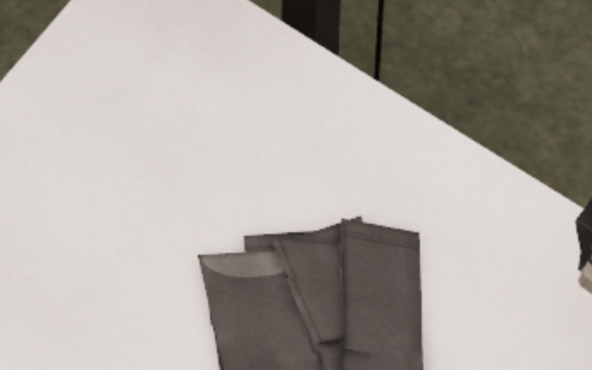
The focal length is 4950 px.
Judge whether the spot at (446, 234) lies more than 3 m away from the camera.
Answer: yes
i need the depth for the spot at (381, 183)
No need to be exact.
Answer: The camera is 4.6 m from the spot at (381, 183).
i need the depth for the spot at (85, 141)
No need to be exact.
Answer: Its depth is about 4.6 m.
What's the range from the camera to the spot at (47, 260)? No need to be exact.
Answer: Depth: 4.5 m.
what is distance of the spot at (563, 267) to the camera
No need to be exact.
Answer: It's 4.5 m away.
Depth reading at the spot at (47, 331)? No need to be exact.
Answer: Close to 4.5 m.
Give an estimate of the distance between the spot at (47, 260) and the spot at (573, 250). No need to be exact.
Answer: About 0.5 m apart.
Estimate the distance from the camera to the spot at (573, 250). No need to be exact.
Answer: I'd say 4.6 m.
